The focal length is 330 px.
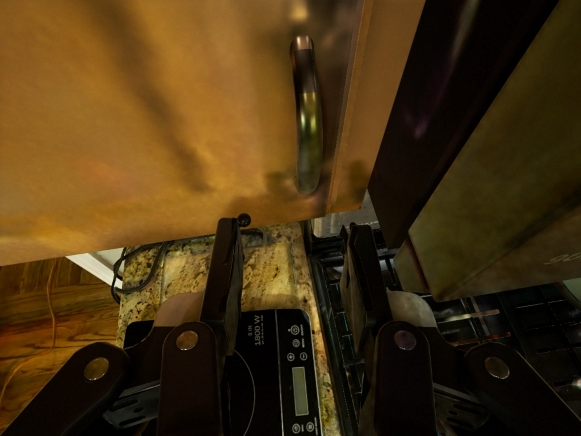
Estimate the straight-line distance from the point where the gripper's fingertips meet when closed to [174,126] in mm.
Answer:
71

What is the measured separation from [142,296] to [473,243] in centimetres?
73.5

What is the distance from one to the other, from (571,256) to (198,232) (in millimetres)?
191

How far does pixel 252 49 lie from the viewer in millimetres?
112

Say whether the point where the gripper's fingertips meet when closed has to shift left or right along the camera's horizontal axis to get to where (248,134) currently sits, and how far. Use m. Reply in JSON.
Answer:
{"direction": "left", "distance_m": 0.019}

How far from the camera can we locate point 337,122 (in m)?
0.149

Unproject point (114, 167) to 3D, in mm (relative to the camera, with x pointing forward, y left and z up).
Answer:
(154, 82, 23)

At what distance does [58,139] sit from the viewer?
13.5 cm

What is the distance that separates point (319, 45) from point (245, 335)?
0.589 meters

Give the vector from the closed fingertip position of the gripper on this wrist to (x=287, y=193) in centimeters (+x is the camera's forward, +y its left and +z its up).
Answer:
(7.3, 0.2, 2.3)

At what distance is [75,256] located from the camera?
0.865m

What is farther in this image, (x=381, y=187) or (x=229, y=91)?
(x=381, y=187)

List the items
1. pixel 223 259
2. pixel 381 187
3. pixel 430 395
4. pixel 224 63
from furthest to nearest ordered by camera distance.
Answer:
pixel 381 187 → pixel 224 63 → pixel 223 259 → pixel 430 395

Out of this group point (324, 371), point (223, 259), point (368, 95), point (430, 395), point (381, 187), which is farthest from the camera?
point (324, 371)

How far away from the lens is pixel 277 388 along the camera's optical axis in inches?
22.79

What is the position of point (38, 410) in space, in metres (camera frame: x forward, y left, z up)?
(0.065, 0.050, -0.038)

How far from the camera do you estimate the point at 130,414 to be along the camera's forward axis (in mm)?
78

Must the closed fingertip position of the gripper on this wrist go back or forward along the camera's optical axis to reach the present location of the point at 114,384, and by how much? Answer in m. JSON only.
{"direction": "back", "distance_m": 0.049}

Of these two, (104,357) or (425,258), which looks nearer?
(104,357)

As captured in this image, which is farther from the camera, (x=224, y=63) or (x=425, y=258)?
(x=425, y=258)

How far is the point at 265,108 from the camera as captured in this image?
5.29 inches

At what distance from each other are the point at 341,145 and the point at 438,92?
0.167 feet

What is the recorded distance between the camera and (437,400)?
3.00 inches

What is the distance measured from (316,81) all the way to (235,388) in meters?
0.590

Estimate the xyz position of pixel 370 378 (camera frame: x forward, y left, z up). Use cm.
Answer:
(8.8, -2.1, -4.3)

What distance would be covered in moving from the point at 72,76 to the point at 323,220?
0.512 metres

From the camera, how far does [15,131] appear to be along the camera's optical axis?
0.421ft
